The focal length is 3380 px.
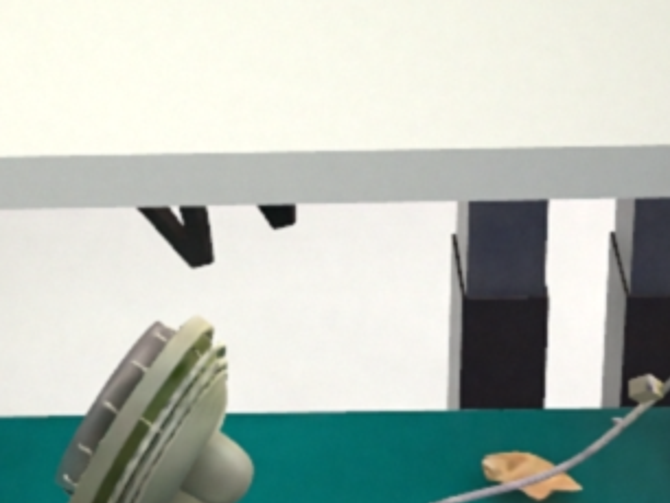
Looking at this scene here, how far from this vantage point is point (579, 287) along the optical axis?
3.186 meters

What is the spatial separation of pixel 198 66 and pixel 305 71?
0.90 inches

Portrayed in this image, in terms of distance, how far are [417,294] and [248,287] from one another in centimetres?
15.9

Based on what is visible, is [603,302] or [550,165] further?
[603,302]

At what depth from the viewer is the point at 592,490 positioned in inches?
61.17

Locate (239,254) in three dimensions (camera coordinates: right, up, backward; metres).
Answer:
(-0.091, -0.003, -3.239)

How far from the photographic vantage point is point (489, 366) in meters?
1.961

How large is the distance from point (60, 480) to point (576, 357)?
1.784 metres

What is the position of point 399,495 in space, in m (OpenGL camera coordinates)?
(0.030, -0.112, -1.549)

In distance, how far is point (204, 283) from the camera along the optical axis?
125.52 inches

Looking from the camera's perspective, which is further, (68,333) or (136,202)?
(68,333)

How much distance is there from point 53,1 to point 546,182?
12.7 cm

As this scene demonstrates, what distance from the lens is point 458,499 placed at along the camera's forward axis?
139.7cm

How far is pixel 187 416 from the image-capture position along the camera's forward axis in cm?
129.7

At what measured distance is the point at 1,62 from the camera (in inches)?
28.31

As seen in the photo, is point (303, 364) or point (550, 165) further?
point (303, 364)

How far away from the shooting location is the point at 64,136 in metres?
0.688
